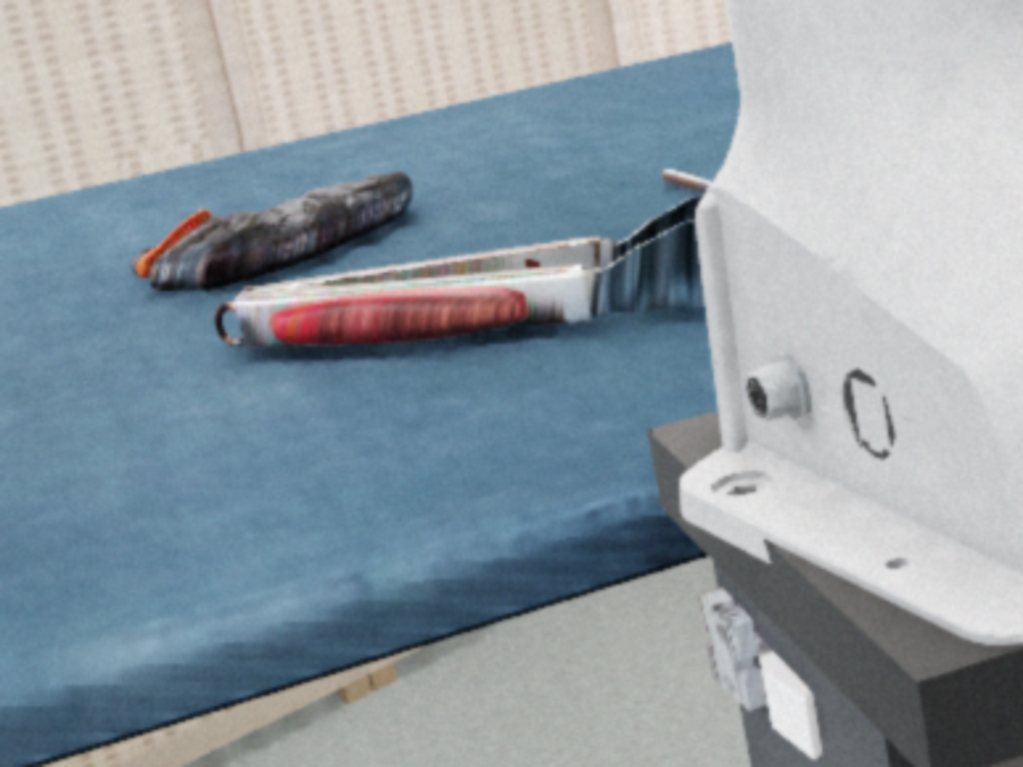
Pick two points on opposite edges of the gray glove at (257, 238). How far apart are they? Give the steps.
True size ≈ 13.4 cm
Edges: (130, 265), (403, 209)
Size in pixels = √((403 − 130)² + (265 − 209)²) = 279 px
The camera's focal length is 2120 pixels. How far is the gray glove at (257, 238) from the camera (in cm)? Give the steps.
Distance = focal length × true size ÷ size in pixels = 2120 × 13.4 ÷ 279 = 101.8 cm
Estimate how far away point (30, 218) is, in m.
1.206
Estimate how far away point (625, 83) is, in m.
1.322
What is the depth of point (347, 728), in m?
2.242
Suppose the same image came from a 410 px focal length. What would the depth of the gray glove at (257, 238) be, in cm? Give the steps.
Distance = focal length × true size ÷ size in pixels = 410 × 13.4 ÷ 279 = 19.7 cm
